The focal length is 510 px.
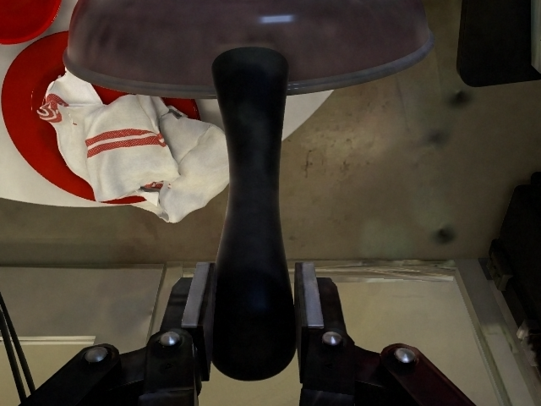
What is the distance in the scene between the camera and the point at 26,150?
0.70 m

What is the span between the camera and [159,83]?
1.066ft

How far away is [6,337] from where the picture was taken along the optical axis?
0.12m

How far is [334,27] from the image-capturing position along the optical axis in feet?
1.05

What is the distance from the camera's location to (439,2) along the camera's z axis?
132.3 centimetres

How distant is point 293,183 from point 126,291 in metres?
0.70

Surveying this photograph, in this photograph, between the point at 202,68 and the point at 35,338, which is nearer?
the point at 202,68

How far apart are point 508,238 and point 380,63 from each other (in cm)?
147.7

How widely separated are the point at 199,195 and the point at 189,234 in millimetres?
1112

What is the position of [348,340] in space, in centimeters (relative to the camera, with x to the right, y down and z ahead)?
(2.1, 3.7, 13.7)

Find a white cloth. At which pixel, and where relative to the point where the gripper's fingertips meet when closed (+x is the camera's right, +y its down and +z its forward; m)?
(112, 158), offset (-0.204, -0.088, 0.494)

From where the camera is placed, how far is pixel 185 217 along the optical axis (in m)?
1.77

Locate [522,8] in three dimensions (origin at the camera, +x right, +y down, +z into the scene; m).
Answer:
(0.292, -0.226, 0.589)

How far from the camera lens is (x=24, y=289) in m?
1.80

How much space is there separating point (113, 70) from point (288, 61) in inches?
4.66

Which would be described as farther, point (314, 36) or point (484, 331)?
point (484, 331)

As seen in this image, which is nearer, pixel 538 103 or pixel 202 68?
pixel 202 68

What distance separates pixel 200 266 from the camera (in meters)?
0.17
